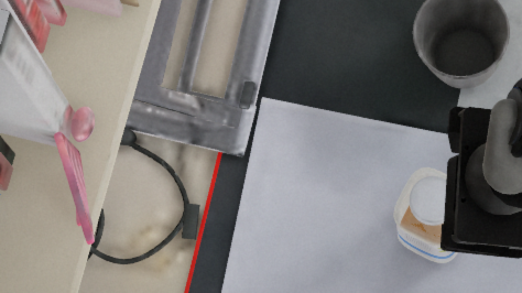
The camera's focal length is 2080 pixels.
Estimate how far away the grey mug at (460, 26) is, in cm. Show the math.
Actual size ≈ 8.3 cm
Edge pixels: (413, 29), (508, 24)
Apparent size = √((508 - 413)² + (29 - 24)²) = 95 px
Distance = focal length · actual size / apparent size = 2080 · 8.3 / 95 = 181.7 cm
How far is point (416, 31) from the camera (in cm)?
182.2
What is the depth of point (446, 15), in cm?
187.9
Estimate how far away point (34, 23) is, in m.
1.384
